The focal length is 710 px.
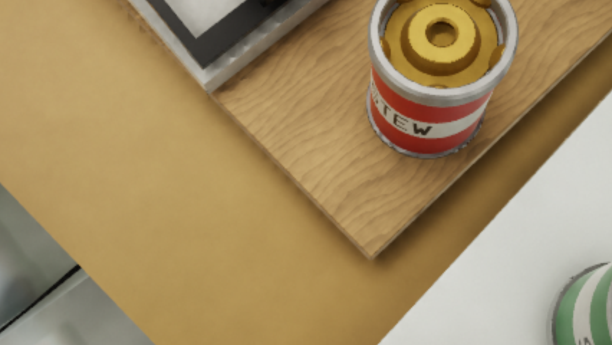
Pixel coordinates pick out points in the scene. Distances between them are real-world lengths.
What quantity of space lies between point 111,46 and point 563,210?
230mm

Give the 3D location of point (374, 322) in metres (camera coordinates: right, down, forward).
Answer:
(0.031, 0.068, 0.322)

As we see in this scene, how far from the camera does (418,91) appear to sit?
0.249 metres

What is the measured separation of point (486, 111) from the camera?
321mm

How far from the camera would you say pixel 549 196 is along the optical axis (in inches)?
11.26

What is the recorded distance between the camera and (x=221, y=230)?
0.330 metres

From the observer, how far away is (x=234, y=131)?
34.4 centimetres

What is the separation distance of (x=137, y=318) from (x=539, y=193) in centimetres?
18.4

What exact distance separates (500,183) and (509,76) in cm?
5.0

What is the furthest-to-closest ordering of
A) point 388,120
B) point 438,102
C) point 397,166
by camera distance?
point 397,166, point 388,120, point 438,102

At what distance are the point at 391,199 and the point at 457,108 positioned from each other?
0.063 m

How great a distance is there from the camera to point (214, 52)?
0.318 m

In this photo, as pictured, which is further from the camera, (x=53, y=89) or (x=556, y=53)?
(x=53, y=89)

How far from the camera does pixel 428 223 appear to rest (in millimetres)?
328

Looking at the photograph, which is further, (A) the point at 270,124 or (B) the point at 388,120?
(A) the point at 270,124

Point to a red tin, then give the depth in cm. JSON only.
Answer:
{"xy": [402, 99], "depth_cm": 26.5}

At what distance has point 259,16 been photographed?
0.321 m

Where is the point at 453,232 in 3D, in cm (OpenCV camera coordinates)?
(6.8, 2.8, 33.1)
